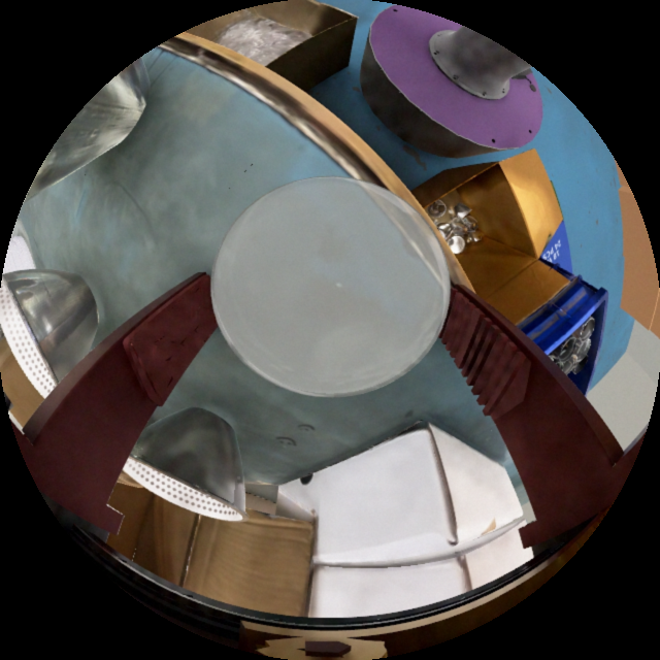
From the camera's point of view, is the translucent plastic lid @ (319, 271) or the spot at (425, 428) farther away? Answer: the spot at (425, 428)
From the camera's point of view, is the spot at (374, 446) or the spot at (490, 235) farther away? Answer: the spot at (490, 235)
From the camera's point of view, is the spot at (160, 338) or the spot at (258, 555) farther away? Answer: the spot at (258, 555)
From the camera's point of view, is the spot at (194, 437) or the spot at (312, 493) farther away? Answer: the spot at (312, 493)
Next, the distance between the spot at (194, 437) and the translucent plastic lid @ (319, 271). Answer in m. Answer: ~0.086m
